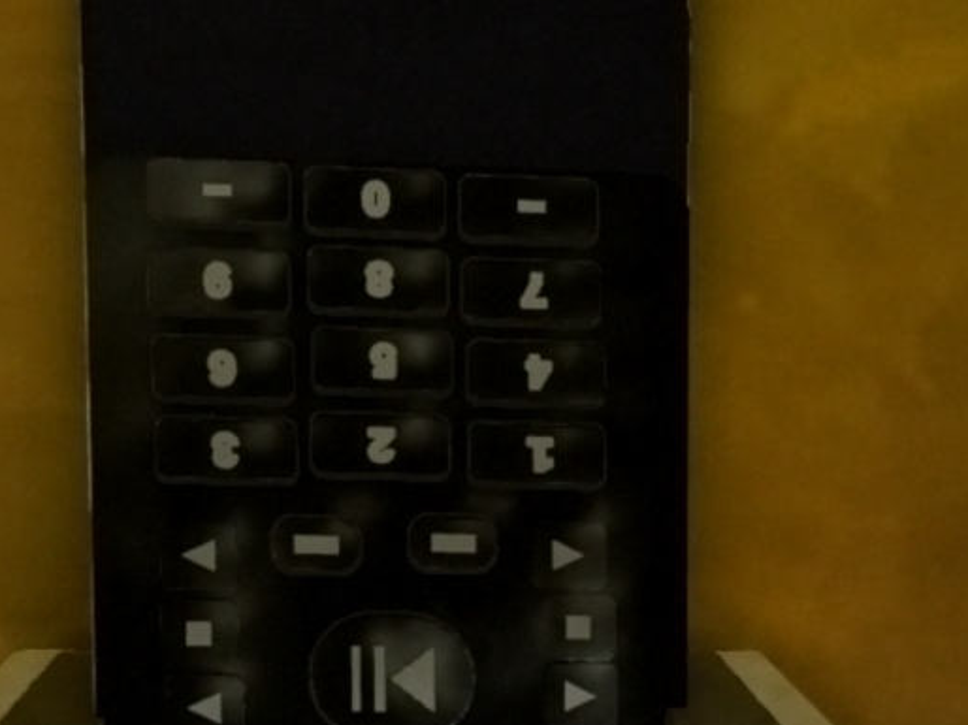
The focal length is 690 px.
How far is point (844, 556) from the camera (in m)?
0.088
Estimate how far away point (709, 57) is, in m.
0.077
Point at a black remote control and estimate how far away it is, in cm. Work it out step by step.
Position in the image: (373, 456)
Opposite edges: (88, 431), (688, 431)
Apparent size = 688 - 88 = 600 px
Actual size ≈ 5.6 cm
Distance from the camera = focal length · actual size / apparent size = 690 · 5.6 / 600 = 6.4 cm
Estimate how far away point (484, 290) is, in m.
0.064
